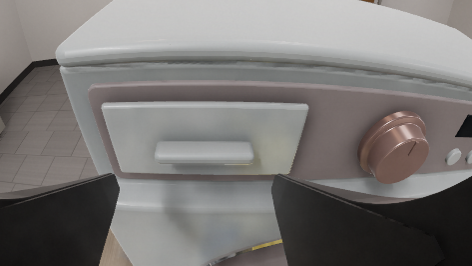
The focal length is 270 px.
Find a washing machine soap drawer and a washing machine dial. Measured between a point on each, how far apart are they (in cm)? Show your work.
Washing machine soap drawer: at (240, 141), depth ≈ 13.5 cm
Washing machine dial: at (393, 142), depth ≈ 11.9 cm
Offset in the image plane ≈ 8.3 cm
Depth offset = 13.5 - 11.9 = 1.6 cm
Distance = sqrt(offset in the image plane^2 + depth offset^2) = sqrt(8.3^2 + 1.6^2) = 8.5 cm
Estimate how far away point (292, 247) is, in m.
0.091
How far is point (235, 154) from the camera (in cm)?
12.8
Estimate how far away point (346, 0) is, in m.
0.196
